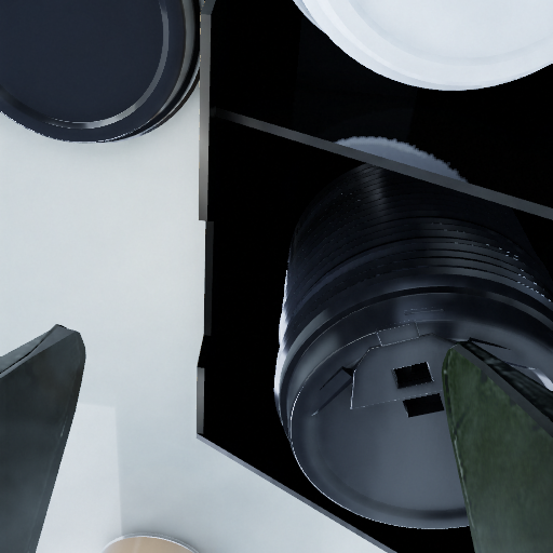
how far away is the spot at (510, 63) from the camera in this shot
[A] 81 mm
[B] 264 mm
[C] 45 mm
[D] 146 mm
[D] 146 mm
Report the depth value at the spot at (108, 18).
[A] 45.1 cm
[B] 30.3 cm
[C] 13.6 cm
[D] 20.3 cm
[D] 20.3 cm
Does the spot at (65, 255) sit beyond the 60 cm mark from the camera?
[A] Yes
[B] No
[B] No
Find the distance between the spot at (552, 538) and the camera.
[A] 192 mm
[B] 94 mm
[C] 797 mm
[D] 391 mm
[B] 94 mm
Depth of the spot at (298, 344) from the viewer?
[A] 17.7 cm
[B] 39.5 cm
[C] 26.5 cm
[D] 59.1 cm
[A] 17.7 cm
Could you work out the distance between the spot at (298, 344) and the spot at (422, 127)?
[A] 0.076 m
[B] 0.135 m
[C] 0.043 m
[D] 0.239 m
[A] 0.076 m
